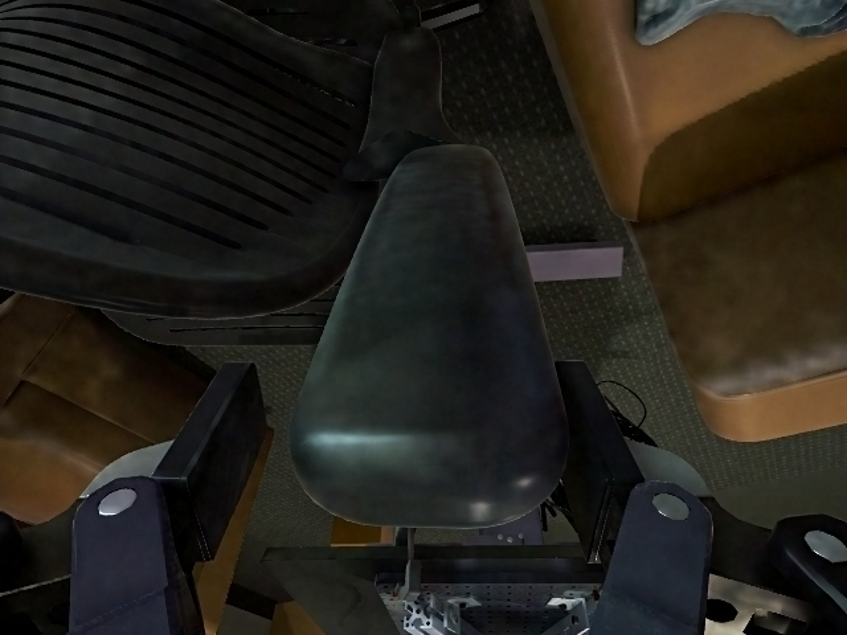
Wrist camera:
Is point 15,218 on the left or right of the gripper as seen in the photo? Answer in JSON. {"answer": "left"}
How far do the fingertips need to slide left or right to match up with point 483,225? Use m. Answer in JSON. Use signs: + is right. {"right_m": 0.02}
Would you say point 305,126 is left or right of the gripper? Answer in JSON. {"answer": "left"}
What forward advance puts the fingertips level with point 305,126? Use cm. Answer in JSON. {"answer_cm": 24}
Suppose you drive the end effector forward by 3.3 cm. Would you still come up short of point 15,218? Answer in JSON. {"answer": false}
